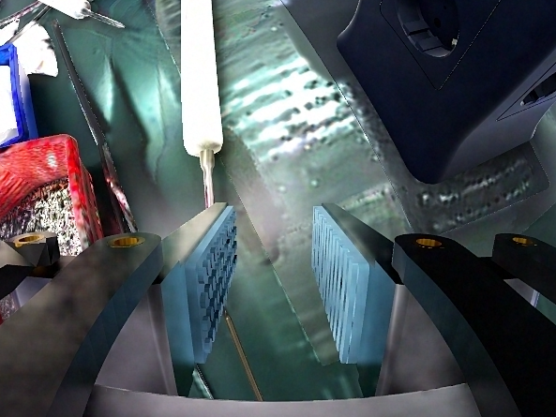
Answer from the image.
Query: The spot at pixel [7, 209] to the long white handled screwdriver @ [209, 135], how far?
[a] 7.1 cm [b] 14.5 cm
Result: b
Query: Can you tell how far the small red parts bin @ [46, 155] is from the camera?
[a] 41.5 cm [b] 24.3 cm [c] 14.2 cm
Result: c
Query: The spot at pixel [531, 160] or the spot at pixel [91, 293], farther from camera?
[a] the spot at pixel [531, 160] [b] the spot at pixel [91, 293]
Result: a
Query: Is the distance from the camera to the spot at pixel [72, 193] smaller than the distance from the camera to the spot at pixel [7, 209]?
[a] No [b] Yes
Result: b
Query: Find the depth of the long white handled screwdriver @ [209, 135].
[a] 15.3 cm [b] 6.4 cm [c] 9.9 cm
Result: a
